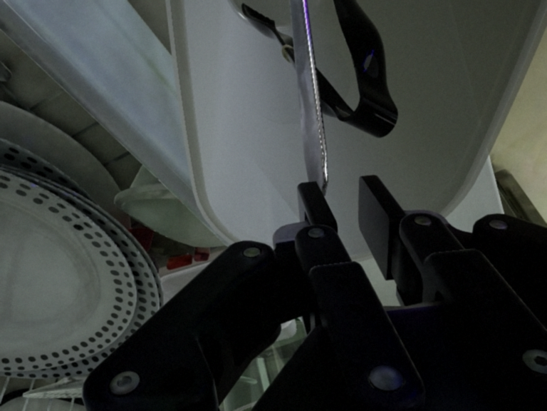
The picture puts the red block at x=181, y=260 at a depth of 46.9 cm.
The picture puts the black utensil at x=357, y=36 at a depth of 20.6 cm.
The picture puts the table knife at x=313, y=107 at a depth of 20.6 cm.
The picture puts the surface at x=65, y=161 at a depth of 37.2 cm.
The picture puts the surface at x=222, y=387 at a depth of 11.0 cm.
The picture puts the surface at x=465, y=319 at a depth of 9.0 cm.
